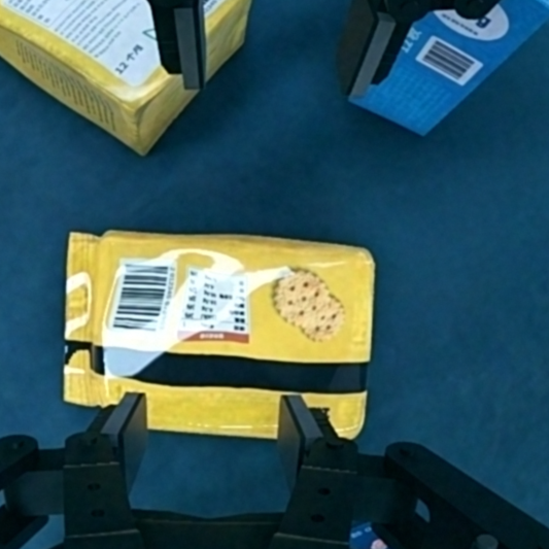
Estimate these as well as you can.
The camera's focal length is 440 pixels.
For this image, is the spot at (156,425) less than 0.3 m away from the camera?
Yes.
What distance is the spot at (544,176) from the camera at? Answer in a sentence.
Measured from the camera, the spot at (544,176) is 0.27 m away.
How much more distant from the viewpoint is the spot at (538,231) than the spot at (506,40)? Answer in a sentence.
The depth of the spot at (538,231) exceeds that of the spot at (506,40) by 0.11 m.
